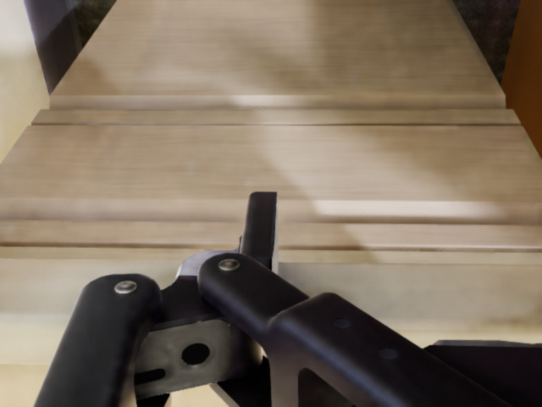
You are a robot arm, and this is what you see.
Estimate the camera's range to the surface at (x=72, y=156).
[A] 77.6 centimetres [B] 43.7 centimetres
B
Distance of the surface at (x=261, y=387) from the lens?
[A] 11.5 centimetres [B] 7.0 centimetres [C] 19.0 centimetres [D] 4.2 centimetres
A
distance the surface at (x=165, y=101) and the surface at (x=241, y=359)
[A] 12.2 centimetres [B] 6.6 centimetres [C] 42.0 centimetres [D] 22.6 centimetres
C
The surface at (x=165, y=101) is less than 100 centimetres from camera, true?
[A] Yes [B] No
A
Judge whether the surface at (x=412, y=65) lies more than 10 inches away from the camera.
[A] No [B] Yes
B
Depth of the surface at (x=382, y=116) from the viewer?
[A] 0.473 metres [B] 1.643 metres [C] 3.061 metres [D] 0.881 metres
A
